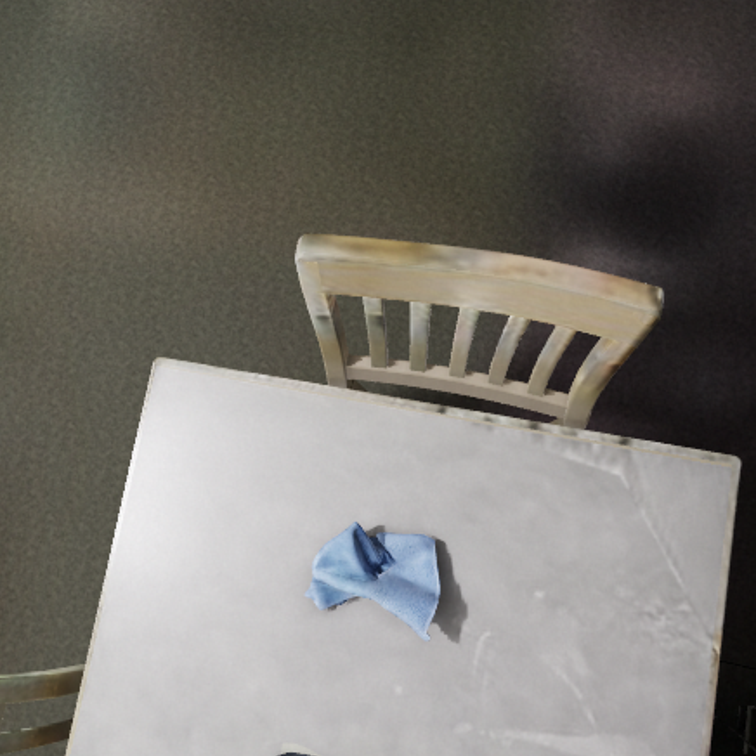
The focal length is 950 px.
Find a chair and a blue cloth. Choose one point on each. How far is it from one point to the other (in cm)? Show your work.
Chair: at (590, 307), depth ≈ 111.4 cm
Blue cloth: at (389, 555), depth ≈ 117.8 cm
Offset across the image ≈ 38.4 cm
Depth offset = 117.8 - 111.4 = 6.4 cm
Straight-line distance = sqrt(offset across the image^2 + depth offset^2) = sqrt(38.4^2 + 6.4^2) = 38.9 cm
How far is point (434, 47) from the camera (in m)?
2.138
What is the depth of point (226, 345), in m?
2.064
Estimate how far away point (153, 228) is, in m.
2.147
